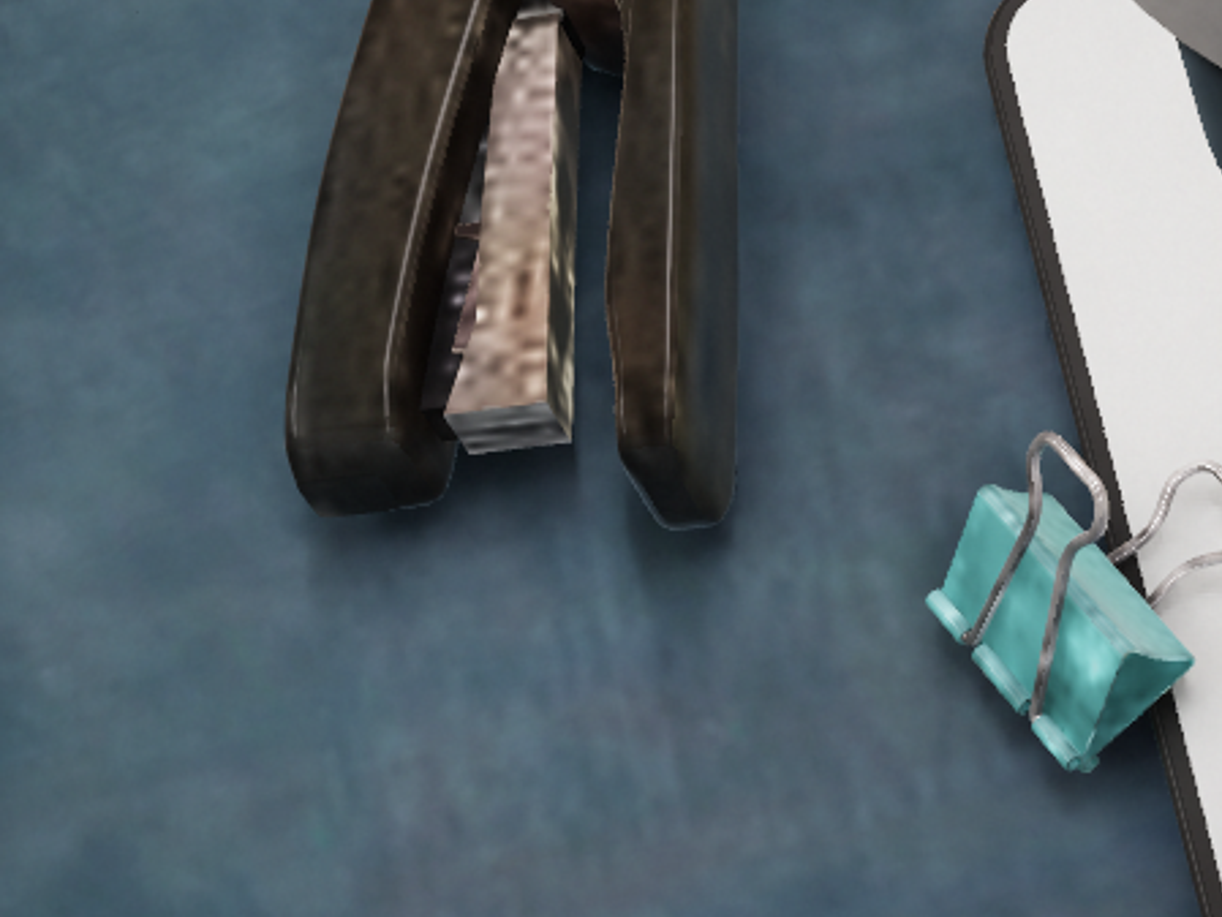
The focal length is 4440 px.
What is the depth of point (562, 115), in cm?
59.8
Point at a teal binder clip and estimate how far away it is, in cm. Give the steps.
Pixel: (1041, 657)
Endpoints: (1011, 490), (1193, 666)
Size in pixels = √((1193 − 1011)² + (666 − 490)²) = 253 px
Real size ≈ 3.3 cm
Distance = focal length × real size ÷ size in pixels = 4440 × 3.3 ÷ 253 = 57.9 cm
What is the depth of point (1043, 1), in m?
0.604
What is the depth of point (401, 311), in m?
0.576
